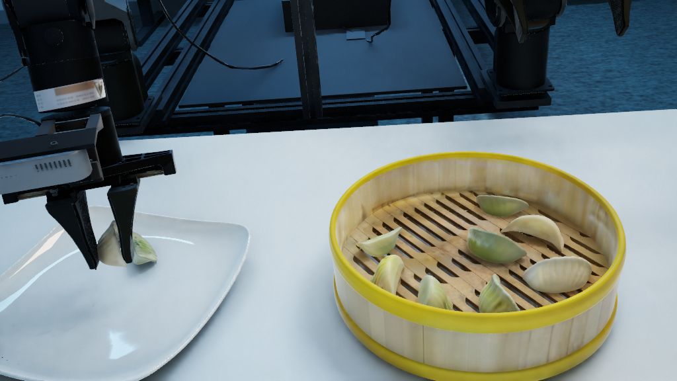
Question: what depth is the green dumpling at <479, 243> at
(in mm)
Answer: roughly 584 mm

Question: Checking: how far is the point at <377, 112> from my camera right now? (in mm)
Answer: roughly 1043 mm

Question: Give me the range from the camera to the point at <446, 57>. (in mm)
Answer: roughly 1169 mm

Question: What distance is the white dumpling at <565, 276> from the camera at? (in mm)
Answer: roughly 539 mm

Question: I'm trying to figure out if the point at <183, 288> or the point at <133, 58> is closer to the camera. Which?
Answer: the point at <183, 288>

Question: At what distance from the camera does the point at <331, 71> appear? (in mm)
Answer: roughly 1155 mm

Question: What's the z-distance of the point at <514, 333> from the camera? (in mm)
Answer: roughly 469 mm

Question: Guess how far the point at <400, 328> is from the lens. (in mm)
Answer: roughly 495 mm

